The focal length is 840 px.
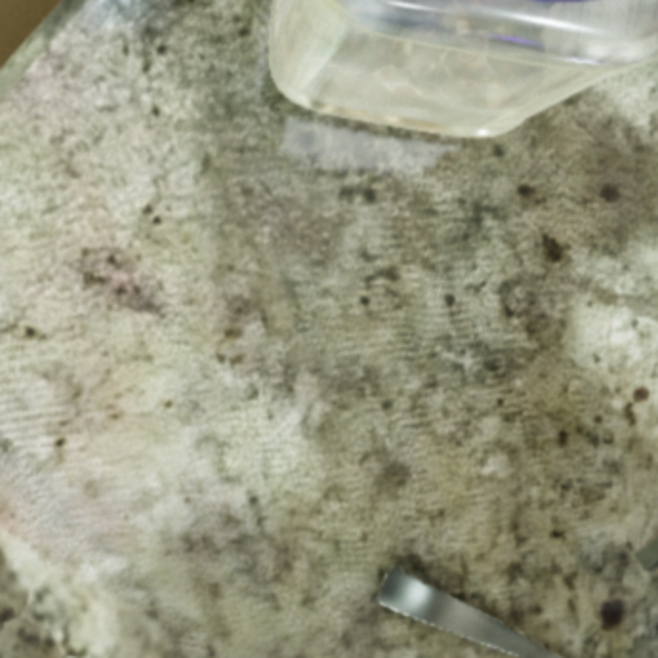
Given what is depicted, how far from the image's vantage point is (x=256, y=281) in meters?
0.36

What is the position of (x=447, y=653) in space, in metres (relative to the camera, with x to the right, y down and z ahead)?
(0.047, 0.131, 0.379)

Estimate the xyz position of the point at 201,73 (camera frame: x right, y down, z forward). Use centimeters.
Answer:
(-5.6, -11.1, 34.9)

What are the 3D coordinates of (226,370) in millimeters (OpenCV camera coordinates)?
(-44, 16, 358)

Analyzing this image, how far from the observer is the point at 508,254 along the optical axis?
1.229ft

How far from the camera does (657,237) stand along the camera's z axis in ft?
1.26

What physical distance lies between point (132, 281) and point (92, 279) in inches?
0.66

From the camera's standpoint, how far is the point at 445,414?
0.37 meters

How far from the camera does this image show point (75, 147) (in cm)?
34.3

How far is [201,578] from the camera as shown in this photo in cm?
36.1

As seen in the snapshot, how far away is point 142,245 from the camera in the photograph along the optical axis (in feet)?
1.15

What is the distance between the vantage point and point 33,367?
34.5 cm

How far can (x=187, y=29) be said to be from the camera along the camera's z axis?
34.7 cm
